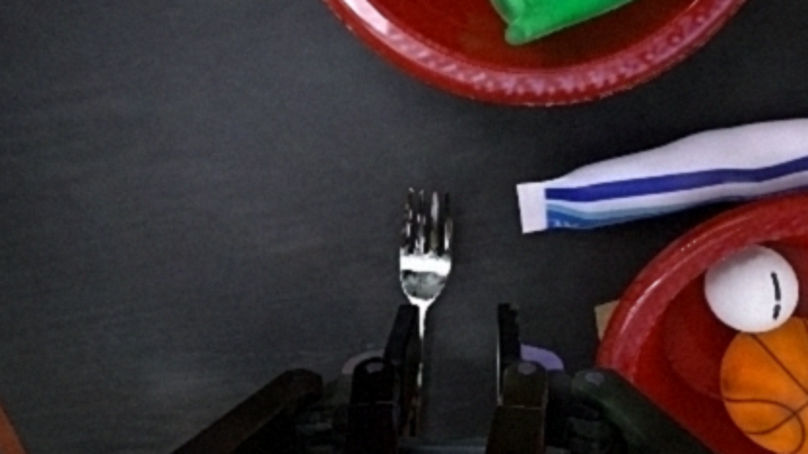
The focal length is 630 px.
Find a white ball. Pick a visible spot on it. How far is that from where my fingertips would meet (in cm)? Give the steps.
Where the fingertips would meet: at (458, 331), depth: about 22.1 cm
White ball: at (754, 276), depth: about 27.3 cm
Forward = object depth - fingertip depth = 27.3 - 22.1 = 5.2 cm
Right of the fingertips: about 12.6 cm
Down from the fingertips: about -1.1 cm
Distance = sqrt(forward^2 + right^2 + down^2) = sqrt(5.2^2 + 12.6^2 + (-1.1)^2) = 13.7 cm
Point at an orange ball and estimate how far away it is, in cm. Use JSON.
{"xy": [803, 412], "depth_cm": 26.5}
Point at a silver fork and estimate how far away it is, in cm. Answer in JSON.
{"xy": [422, 284], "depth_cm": 30.8}
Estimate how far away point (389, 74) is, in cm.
28.1
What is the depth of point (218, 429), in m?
0.149
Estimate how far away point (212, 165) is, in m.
0.294
